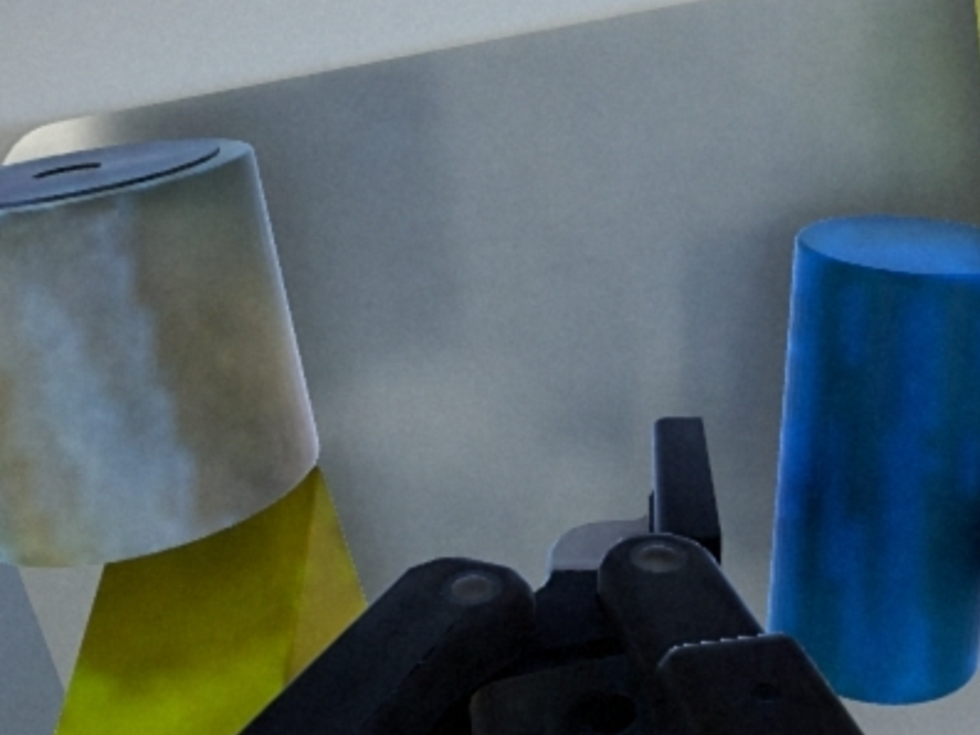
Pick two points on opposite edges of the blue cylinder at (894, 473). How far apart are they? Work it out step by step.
True span ≈ 6.4 cm
Edges: (873, 702), (918, 217)
Span in pixels = √((918 − 873)² + (702 − 217)²) = 487 px
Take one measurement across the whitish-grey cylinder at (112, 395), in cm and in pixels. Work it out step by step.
True span ≈ 5.2 cm
Edges: (52, 155), (151, 552)
Span in pixels = √((151 − 52)² + (552 − 155)²) = 409 px
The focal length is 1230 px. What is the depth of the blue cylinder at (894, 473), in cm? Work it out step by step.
Depth = focal length × true span ÷ span in pixels = 1230 × 6.4 ÷ 487 = 16.2 cm
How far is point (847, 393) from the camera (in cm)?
15.1
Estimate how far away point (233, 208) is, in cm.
14.6
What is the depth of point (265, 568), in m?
0.173
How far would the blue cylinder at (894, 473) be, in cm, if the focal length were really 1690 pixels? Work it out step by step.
Depth = focal length × true span ÷ span in pixels = 1690 × 6.4 ÷ 487 = 22.2 cm
